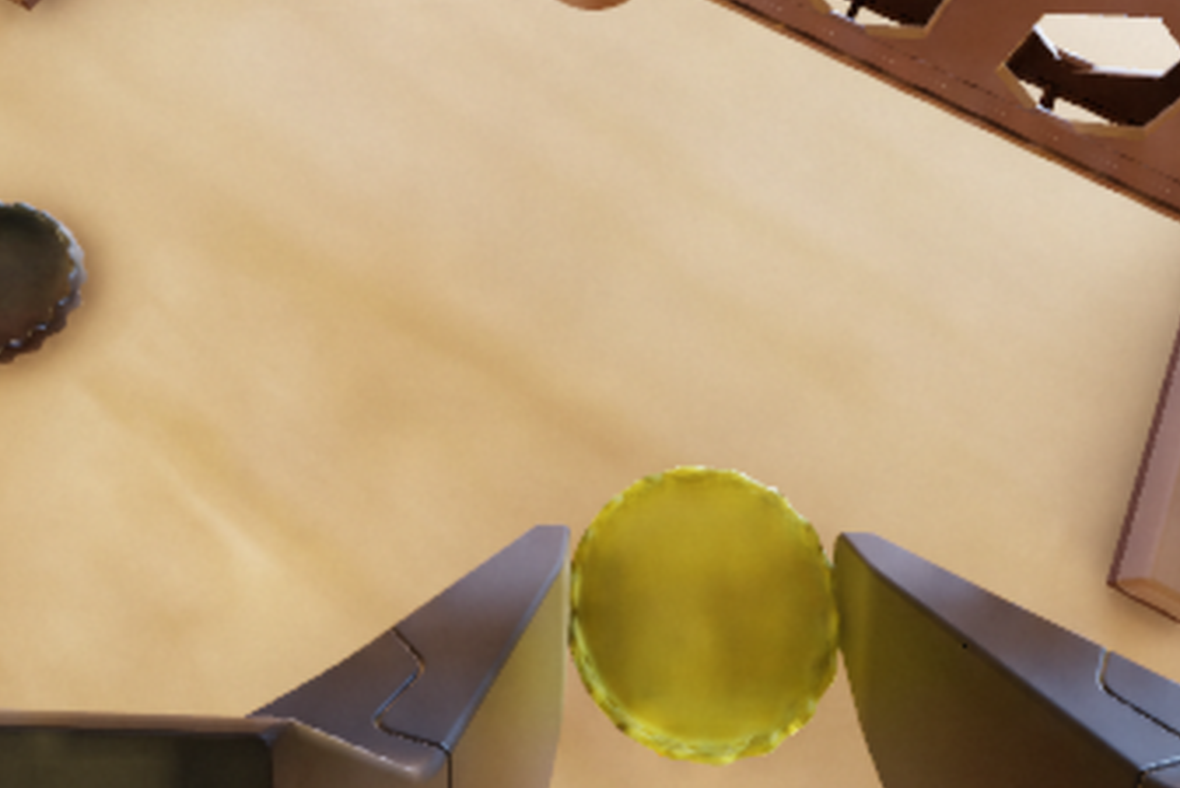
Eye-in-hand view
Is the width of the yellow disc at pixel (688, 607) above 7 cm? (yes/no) no
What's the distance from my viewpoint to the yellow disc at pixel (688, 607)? 10.2 cm
